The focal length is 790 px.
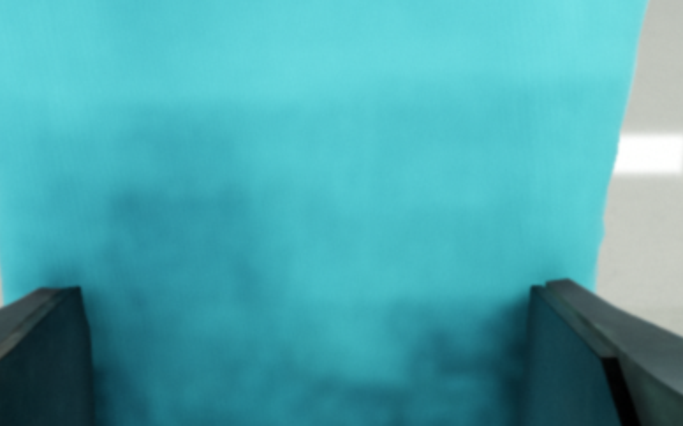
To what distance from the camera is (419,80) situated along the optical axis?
113 mm

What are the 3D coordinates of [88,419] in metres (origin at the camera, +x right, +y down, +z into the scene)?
(-0.040, 0.033, 0.122)

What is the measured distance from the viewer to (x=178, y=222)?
11.8cm

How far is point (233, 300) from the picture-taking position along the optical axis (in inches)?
4.84

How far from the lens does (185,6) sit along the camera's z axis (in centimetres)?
10.6

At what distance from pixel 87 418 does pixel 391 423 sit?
0.165 feet

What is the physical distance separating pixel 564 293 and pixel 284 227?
0.139ft

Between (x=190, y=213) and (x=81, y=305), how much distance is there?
2.2cm

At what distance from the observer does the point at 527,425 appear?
0.133 metres

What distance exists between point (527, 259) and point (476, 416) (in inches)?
1.23

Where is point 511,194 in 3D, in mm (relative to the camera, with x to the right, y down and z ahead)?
(25, -3, 119)

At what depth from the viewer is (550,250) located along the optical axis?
0.124 meters

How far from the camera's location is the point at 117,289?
11.9cm

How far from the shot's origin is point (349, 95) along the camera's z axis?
113mm

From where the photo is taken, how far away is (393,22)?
0.359ft

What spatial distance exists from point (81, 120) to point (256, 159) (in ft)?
0.085

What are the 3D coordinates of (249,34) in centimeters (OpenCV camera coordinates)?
(-1.3, -2.5, 10.9)
